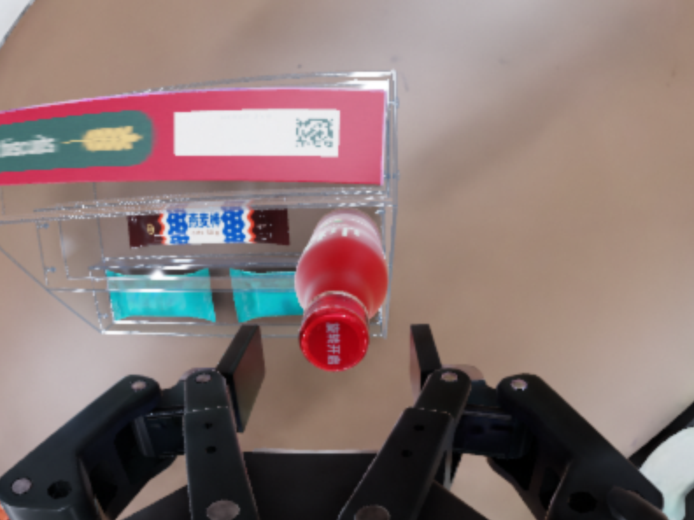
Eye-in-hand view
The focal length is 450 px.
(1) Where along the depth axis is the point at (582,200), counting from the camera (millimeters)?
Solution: 409 millimeters
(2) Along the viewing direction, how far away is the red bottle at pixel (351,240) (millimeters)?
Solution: 234 millimeters
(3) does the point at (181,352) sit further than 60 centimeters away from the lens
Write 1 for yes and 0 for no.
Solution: 0
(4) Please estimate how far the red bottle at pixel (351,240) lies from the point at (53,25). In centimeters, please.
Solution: 43.9 centimeters
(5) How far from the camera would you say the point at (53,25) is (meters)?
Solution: 0.377 meters
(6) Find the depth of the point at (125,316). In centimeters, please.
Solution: 44.1 centimeters
